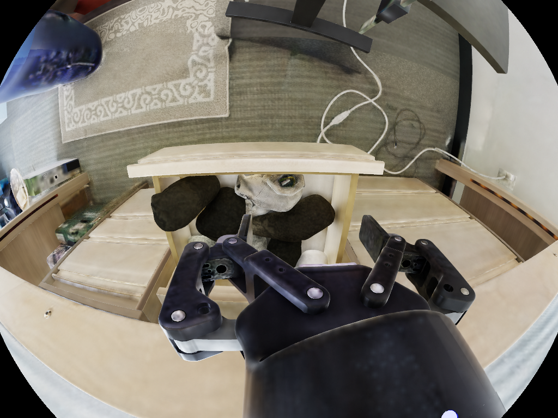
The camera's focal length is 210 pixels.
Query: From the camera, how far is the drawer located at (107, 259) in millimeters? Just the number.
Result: 416
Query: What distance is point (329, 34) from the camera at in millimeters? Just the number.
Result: 603
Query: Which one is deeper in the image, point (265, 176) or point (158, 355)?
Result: point (265, 176)
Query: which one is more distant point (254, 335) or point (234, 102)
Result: point (234, 102)
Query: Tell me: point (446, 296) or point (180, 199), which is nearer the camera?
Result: point (446, 296)
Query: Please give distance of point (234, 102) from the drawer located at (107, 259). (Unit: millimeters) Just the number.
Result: 751
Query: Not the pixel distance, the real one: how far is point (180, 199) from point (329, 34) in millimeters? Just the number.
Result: 814
